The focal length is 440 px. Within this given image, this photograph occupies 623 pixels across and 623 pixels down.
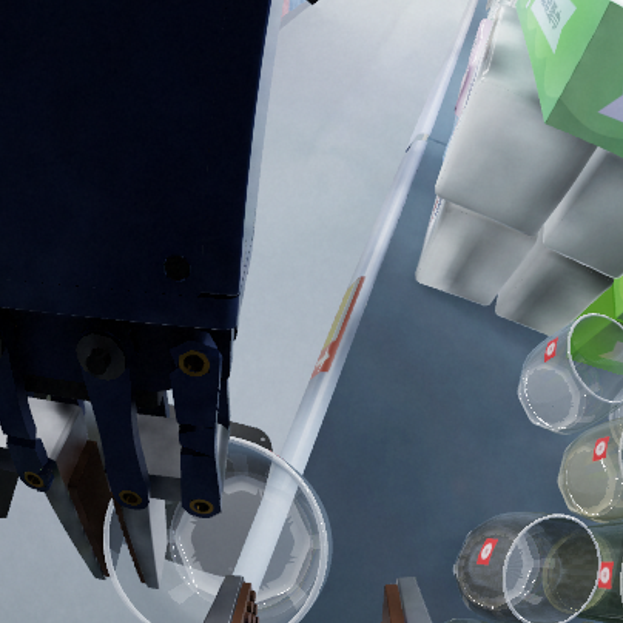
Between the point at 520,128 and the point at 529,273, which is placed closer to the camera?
the point at 520,128

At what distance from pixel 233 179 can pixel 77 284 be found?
0.032 metres

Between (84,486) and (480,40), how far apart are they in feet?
1.714

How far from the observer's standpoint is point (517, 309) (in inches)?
14.65

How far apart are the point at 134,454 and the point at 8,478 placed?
1.552 feet

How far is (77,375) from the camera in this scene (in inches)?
3.37

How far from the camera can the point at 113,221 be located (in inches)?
2.45

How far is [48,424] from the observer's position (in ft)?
0.351

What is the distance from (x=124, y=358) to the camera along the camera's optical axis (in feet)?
0.254

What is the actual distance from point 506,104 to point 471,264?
6.15 inches

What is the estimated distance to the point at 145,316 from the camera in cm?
7.0

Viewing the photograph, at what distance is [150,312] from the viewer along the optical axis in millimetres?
70

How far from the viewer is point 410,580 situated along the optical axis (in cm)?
9.0

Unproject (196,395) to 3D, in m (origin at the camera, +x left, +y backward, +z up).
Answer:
(0.023, -0.083, -0.016)

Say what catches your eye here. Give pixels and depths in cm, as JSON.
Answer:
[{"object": "clear glass", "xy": [575, 381], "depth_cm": 27.1}, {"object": "glass cup", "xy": [521, 589], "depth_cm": 27.0}, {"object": "green box", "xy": [622, 99], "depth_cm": 16.9}]

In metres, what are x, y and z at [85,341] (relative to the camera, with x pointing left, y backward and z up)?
(0.042, -0.075, -0.006)

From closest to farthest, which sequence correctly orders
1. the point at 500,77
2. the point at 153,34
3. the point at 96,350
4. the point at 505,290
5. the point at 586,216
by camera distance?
the point at 153,34 → the point at 96,350 → the point at 500,77 → the point at 586,216 → the point at 505,290

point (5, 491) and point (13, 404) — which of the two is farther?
point (5, 491)
